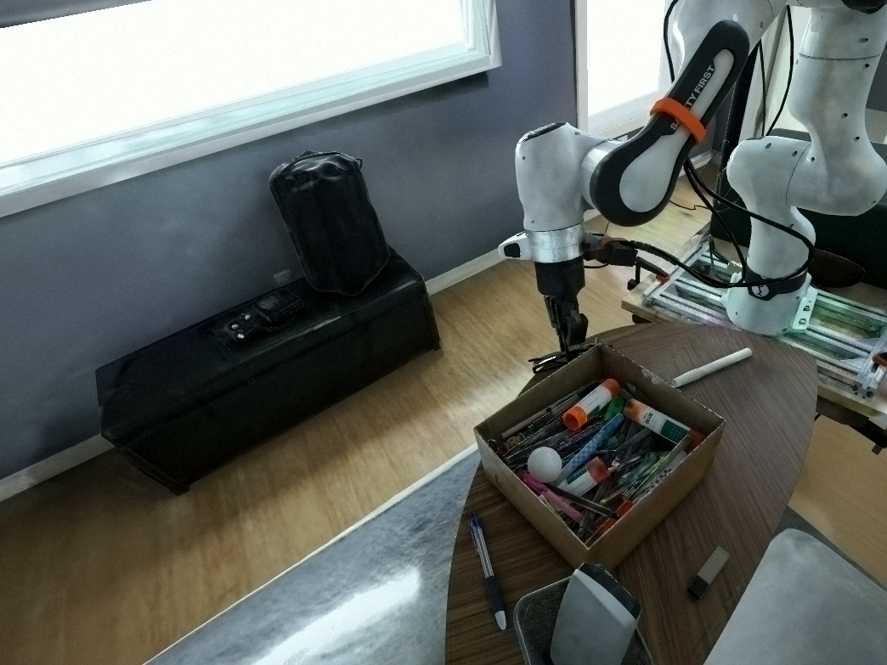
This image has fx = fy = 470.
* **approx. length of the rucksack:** 55.1 centimeters
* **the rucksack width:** 33.8 centimeters
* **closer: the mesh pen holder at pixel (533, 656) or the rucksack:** The mesh pen holder
